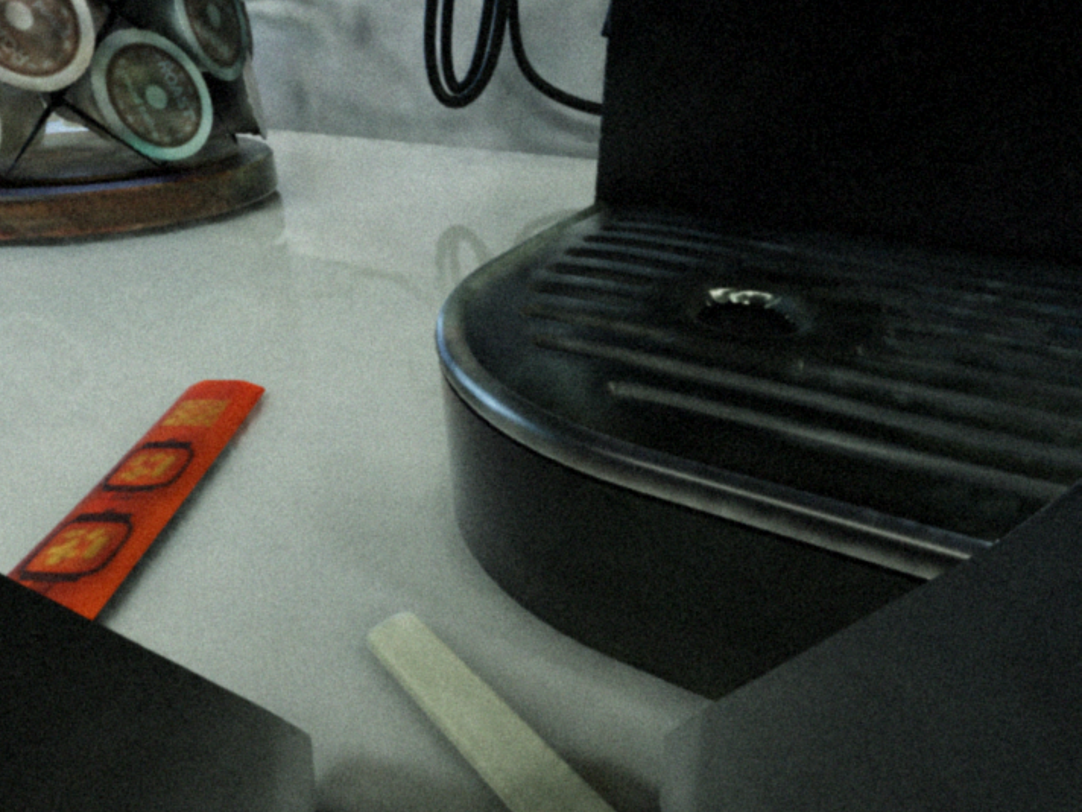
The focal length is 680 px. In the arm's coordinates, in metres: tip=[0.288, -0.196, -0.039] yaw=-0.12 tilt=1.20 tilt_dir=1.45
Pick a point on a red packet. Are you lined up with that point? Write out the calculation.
Red packet: at (140, 481)
Where the gripper would land if lowered straight down: (488, 791)
Offset right in the image ≈ -0.076 m
Offset up in the image ≈ 0.067 m
Image right, in the arm's axes = (cos(yaw), sin(yaw)) = (cos(-0.12), sin(-0.12)) = (0.993, -0.120)
Image up, in the arm's axes = (-sin(yaw), cos(yaw)) = (0.120, 0.993)
Move = offset right × image right + offset up × image up = -0.076 × (0.993, -0.120) + 0.067 × (0.120, 0.993) = (-0.067, 0.076) m
New position = tip + move = (0.288, -0.196) + (-0.067, 0.076) = (0.221, -0.120) m
Length of the move = √((-0.067)² + 0.076²) = 0.101 m
Lined up (within 0.02 m)? 0.101 ≥ 0.02, so no
